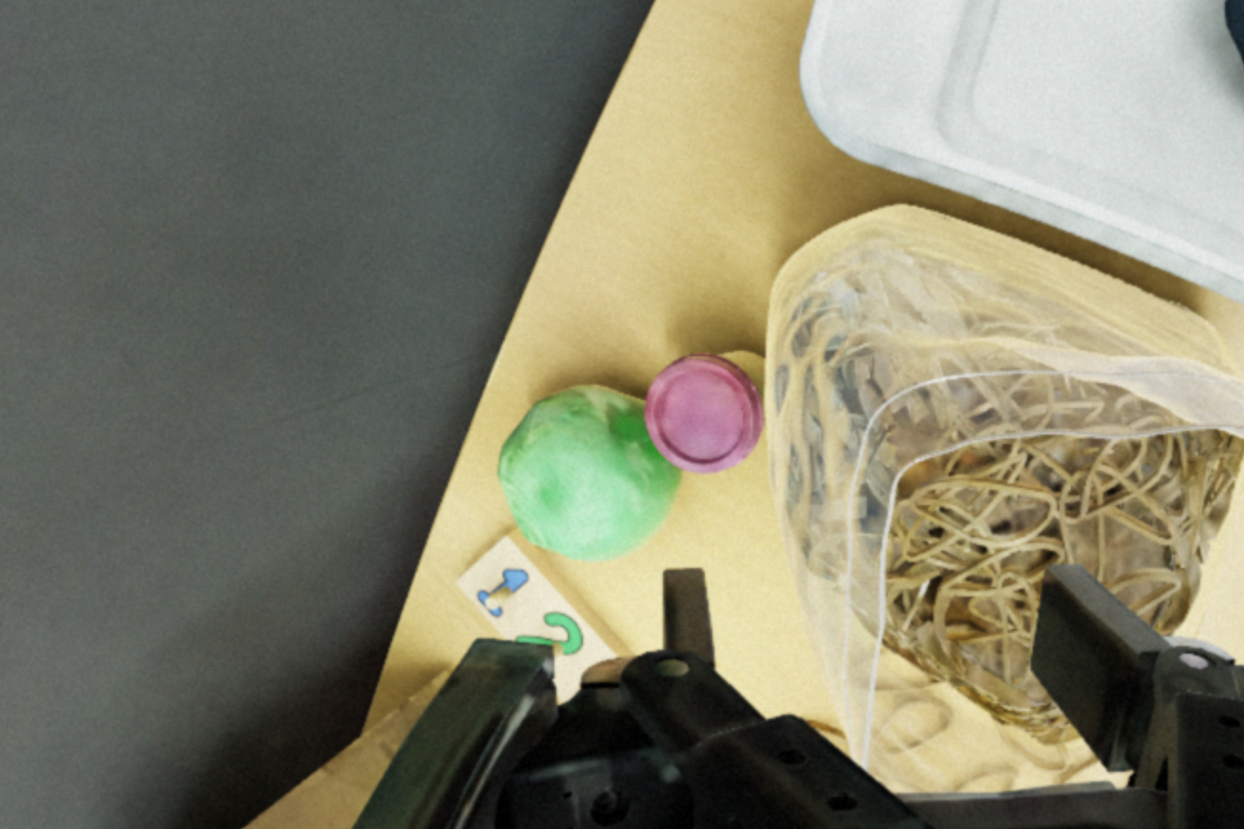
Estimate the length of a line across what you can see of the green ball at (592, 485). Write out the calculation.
Real size ≈ 7.9 cm
Edge pixels: (546, 396), (629, 554)
Size in the image = √((629 - 546)² + (554 - 396)²) = 178 px
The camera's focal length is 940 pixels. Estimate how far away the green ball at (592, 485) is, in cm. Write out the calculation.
Distance = focal length · real size / size in the image = 940 · 7.9 / 178 = 41.7 cm
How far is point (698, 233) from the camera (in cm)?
40.2
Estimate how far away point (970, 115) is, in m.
0.334
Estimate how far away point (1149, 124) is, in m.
0.305
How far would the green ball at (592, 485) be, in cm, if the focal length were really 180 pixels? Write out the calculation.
Distance = focal length · real size / size in the image = 180 · 7.9 / 178 = 8.0 cm
